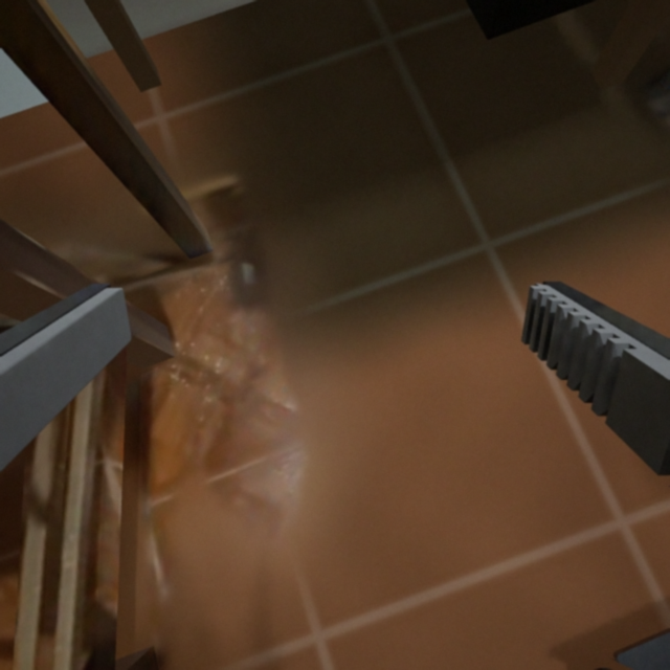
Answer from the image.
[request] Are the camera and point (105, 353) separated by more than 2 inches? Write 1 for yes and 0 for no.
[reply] 1
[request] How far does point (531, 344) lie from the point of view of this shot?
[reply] Roughly 3.7 inches
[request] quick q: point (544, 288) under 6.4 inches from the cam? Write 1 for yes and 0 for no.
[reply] 1
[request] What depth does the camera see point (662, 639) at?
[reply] Roughly 19.6 inches
